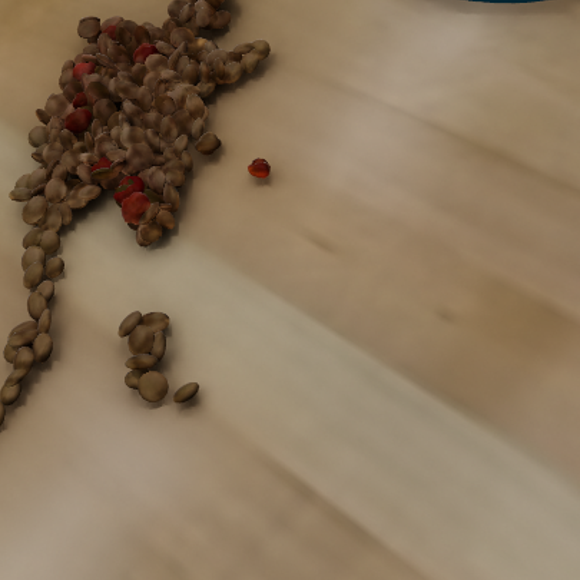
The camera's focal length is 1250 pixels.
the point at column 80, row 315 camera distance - 11 inches
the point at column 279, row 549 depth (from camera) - 9 inches
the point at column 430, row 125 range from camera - 10 inches
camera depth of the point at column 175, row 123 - 11 inches
